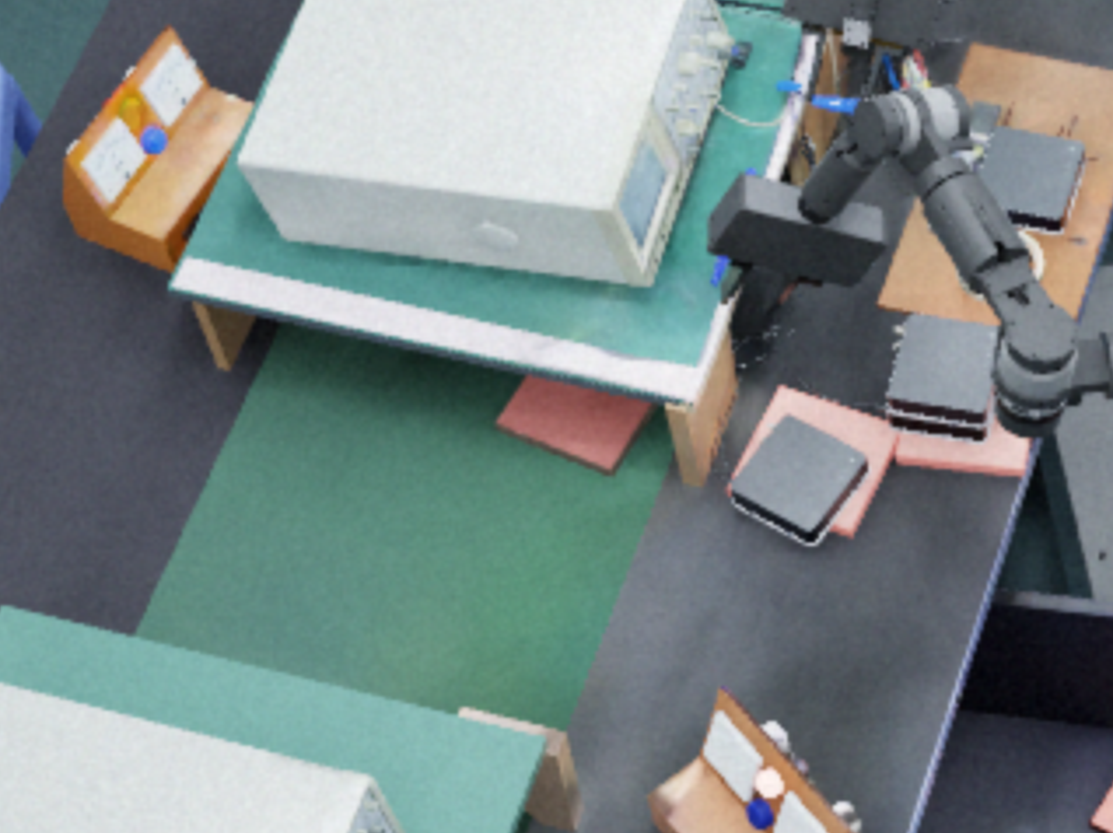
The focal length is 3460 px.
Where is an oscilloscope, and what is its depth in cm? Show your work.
Position in the image: (526, 127)
Opposite edges: (277, 72), (703, 129)
Size in the image = √((703 − 277)² + (129 − 72)²) = 430 px
True size ≈ 44.3 cm
Depth = focal length × true size / size in the image = 3460 × 44.3 / 430 = 356.5 cm
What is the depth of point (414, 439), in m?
3.674
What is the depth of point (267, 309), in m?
3.568
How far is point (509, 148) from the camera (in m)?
3.467
